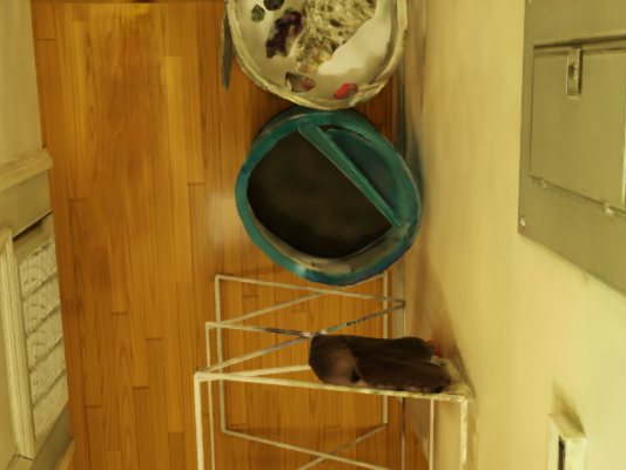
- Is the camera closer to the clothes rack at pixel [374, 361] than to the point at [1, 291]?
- Yes.
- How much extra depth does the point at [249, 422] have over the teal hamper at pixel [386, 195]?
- 63 cm.
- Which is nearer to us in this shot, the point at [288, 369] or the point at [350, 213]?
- The point at [288, 369].
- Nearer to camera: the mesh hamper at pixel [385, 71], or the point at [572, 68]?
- The point at [572, 68].
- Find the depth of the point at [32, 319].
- 221 cm.
